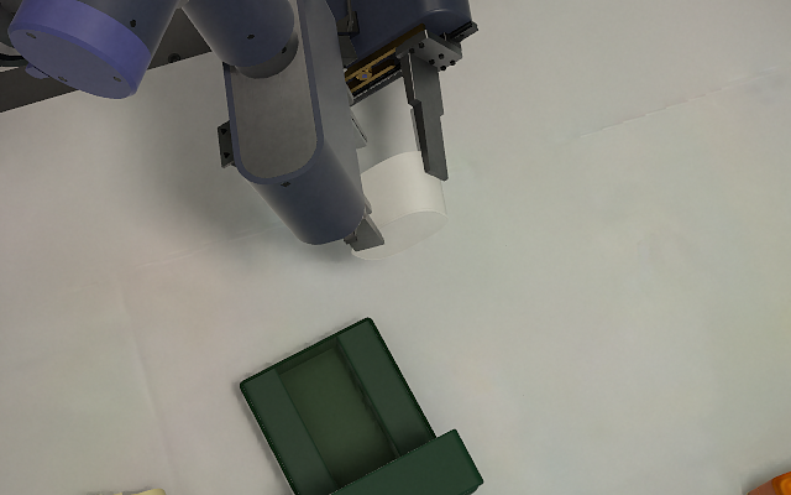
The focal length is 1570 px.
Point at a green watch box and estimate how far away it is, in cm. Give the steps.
Pixel: (340, 406)
Edges: (283, 475), (418, 405)
Size in the image = √((418 − 283)² + (475 − 405)²) = 152 px
Actual size ≈ 10.3 cm
Distance = focal length × actual size ÷ size in the image = 1570 × 10.3 ÷ 152 = 106.4 cm
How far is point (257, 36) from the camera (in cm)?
77.4
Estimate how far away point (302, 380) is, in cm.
110.4
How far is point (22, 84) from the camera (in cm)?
153.5
